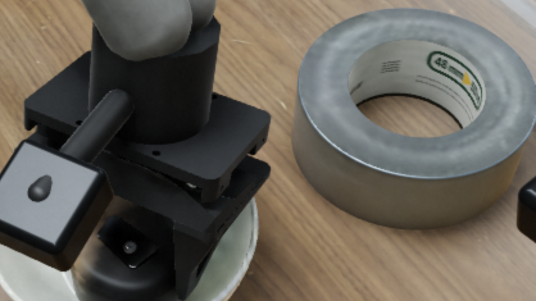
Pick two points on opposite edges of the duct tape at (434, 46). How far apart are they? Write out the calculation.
True span ~ 13.2 cm
Edge pixels: (294, 104), (530, 133)
Span in the image = sqrt((530 - 294)**2 + (133 - 104)**2) = 238 px
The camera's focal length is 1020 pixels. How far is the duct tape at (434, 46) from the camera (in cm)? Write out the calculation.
Distance from the camera = focal length * true span / span in the image = 1020 * 13.2 / 238 = 56.6 cm
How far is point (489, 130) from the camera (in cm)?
57.9
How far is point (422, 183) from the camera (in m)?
0.56
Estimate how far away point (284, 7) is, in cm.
71.8
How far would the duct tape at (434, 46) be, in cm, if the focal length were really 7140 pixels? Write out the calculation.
Distance from the camera = focal length * true span / span in the image = 7140 * 13.2 / 238 = 396.0 cm
